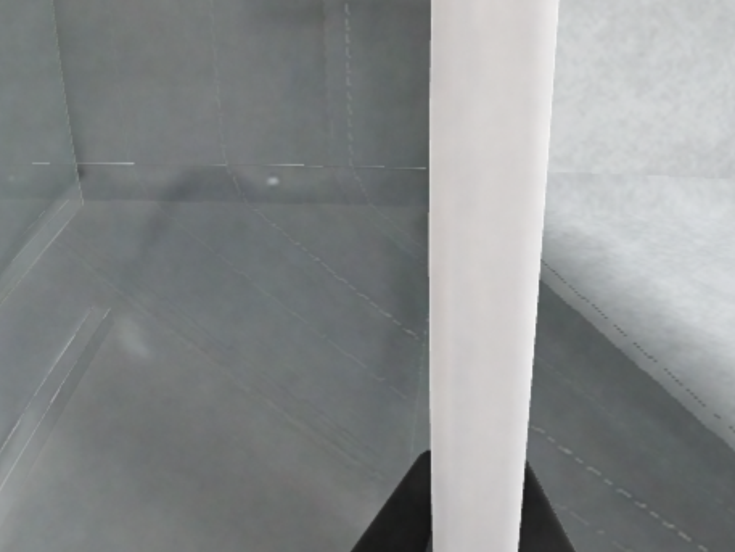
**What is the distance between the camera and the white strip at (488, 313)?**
5.6 cm.

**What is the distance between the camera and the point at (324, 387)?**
33.2 cm.

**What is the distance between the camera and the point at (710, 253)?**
40.6 cm.

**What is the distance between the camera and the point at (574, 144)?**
45.1 cm.

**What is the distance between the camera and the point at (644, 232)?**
42.8 cm.

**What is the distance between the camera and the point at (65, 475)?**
29.3 cm.

